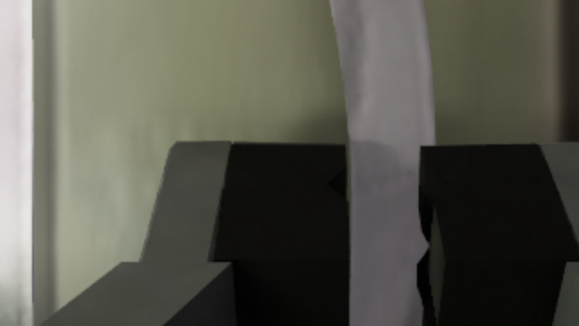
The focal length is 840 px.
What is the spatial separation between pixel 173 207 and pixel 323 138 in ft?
0.10

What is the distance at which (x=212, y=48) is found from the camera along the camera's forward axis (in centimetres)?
8.8

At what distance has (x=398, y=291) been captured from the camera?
7.4 cm

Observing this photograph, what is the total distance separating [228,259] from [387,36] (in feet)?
0.08

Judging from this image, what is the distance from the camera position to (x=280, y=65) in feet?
0.29

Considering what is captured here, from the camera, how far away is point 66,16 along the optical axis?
8.9 centimetres

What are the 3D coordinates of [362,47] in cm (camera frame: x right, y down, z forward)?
(0.6, -1.0, 7.1)

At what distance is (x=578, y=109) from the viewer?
3.43 inches

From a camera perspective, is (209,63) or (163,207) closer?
(163,207)

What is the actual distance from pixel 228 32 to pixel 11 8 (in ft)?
0.07

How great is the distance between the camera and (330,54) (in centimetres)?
8.8

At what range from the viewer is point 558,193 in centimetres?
6.3

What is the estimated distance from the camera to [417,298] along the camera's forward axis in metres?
0.07

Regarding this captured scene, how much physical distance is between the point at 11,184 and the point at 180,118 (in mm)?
19

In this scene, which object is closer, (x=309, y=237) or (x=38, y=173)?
(x=309, y=237)

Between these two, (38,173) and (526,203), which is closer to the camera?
(526,203)

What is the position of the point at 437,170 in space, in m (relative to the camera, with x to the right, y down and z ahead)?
(0.012, 0.001, 0.065)

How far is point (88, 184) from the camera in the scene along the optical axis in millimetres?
89

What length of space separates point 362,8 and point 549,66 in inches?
1.08

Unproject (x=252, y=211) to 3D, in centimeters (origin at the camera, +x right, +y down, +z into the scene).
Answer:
(-0.3, 0.4, 6.1)
